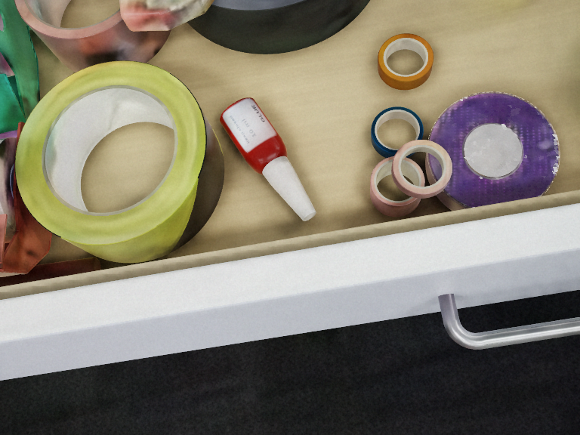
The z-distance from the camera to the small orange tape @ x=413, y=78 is 37.2 cm.
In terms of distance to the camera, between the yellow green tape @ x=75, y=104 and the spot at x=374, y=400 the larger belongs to the spot at x=374, y=400.
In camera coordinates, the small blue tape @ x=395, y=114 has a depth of 37.2 cm.
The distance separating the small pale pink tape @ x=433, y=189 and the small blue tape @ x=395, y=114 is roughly 6.5 cm.
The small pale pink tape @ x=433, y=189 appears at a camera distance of 33.2 cm.
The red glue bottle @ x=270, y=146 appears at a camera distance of 35.9 cm.
